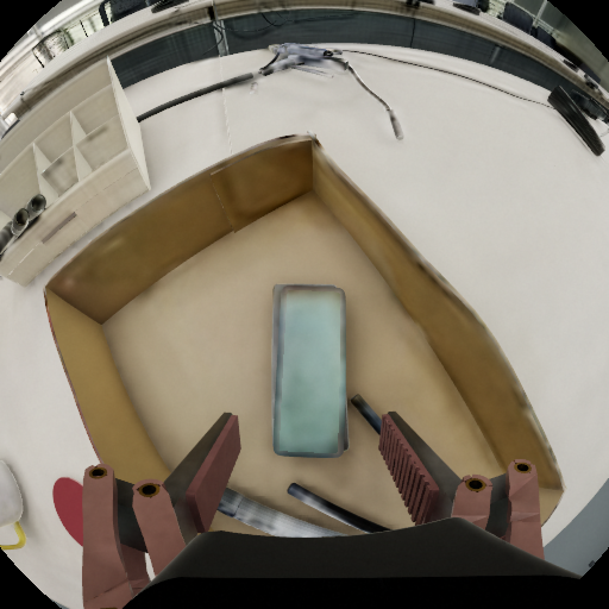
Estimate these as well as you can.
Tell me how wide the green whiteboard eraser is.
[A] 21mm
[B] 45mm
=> B
